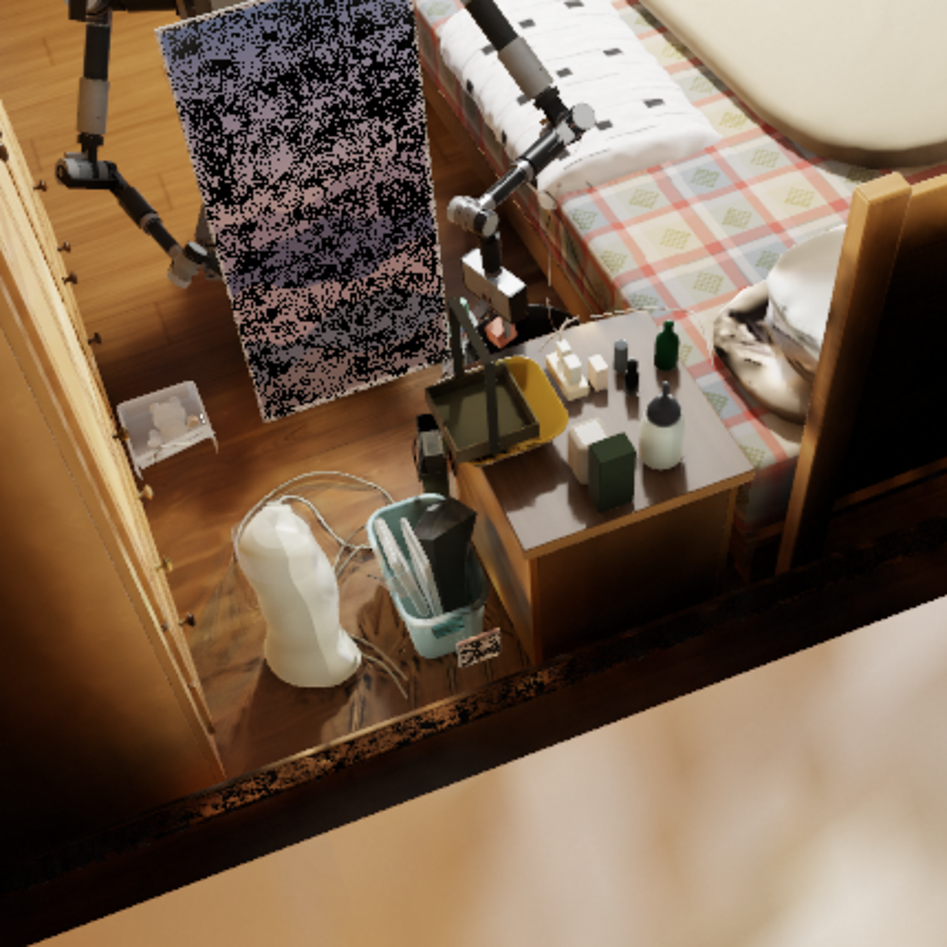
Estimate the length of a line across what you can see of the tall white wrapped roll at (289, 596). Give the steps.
True size ~ 16.0 cm
Edge pixels: (260, 606), (335, 581)
Size in the image = sqrt((335 - 260)**2 + (606 - 581)**2) = 79 px
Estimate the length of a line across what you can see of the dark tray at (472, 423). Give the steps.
True size ~ 17.1 cm
Edge pixels: (426, 402), (503, 362)
Size in the image = sqrt((503 - 426)**2 + (402 - 362)**2) = 87 px
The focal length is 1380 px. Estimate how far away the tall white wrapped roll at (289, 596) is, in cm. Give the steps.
Distance = focal length * true size / size in the image = 1380 * 16.0 / 79 = 279.5 cm
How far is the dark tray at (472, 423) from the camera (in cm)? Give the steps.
Distance = focal length * true size / size in the image = 1380 * 17.1 / 87 = 271.2 cm
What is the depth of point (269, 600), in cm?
264.2
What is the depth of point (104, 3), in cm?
291.0
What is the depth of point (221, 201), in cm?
161.4
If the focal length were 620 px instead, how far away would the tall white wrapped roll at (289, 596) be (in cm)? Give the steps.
Distance = focal length * true size / size in the image = 620 * 16.0 / 79 = 125.6 cm
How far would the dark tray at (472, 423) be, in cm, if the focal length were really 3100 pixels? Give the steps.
Distance = focal length * true size / size in the image = 3100 * 17.1 / 87 = 609.3 cm
